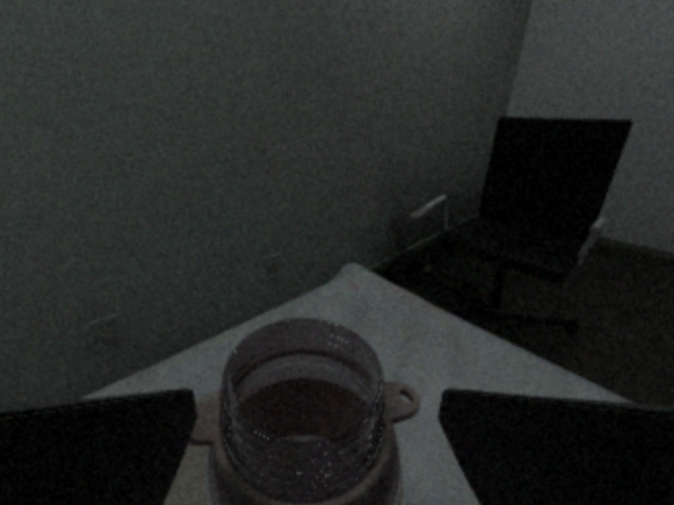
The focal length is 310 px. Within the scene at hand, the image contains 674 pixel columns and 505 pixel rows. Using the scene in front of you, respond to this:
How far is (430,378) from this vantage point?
38.1 centimetres

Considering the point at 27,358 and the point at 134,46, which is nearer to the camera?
the point at 134,46

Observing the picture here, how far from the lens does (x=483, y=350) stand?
43.1 cm

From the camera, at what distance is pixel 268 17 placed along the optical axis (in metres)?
1.009

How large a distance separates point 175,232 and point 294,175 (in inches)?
21.82

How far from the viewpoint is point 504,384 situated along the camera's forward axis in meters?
0.383

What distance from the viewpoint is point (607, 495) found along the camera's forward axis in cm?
5.2

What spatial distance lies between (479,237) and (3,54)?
1601 mm

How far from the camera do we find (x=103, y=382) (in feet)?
3.375

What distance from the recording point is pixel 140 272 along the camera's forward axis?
3.250ft

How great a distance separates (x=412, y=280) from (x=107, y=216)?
5.404 ft

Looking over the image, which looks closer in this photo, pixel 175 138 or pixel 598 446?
pixel 598 446

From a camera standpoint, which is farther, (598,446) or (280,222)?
(280,222)

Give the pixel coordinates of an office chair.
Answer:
(539, 159)

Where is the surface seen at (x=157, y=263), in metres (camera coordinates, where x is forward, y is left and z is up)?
(1.022, 0.635, -0.031)

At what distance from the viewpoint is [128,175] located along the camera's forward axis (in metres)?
0.863

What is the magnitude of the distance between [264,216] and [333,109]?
1.906 feet

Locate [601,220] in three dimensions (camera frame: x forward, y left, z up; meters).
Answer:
(1.116, -0.833, 0.118)
